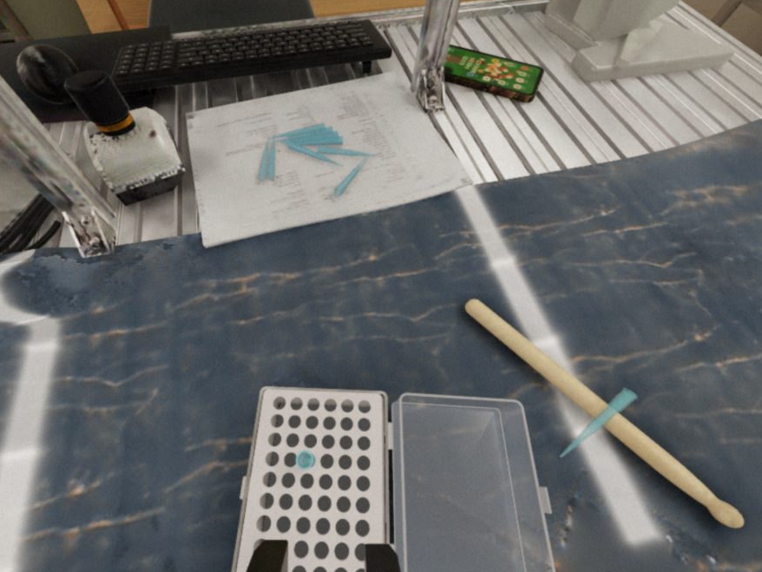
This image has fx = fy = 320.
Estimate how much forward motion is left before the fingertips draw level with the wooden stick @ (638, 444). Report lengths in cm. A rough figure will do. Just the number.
12
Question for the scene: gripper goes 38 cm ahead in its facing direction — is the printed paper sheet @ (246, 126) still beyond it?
No.
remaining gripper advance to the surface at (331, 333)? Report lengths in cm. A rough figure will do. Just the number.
17
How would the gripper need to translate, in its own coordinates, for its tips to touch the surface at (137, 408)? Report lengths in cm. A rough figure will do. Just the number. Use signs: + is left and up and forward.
+16, +1, +14
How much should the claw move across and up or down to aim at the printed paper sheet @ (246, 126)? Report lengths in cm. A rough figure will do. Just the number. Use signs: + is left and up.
+12, +32
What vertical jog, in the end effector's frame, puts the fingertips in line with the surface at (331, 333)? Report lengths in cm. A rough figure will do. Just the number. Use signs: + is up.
+7
